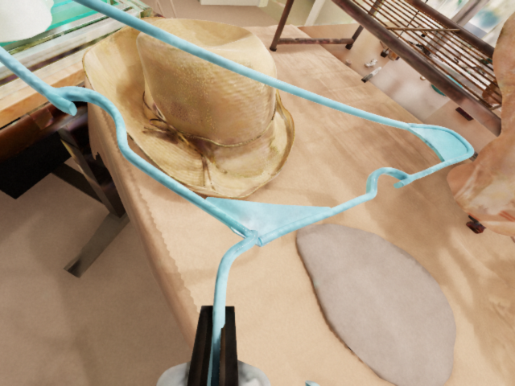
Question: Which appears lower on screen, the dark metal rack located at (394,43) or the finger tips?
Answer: In the photo, the finger tips appear lower than the dark metal rack located at (394,43).

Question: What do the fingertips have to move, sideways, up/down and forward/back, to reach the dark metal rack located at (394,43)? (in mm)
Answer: Go 244 mm right, 200 mm up and 274 mm forward.

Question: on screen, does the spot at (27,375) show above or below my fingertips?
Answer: The spot at (27,375) appears below the fingertips in the image.

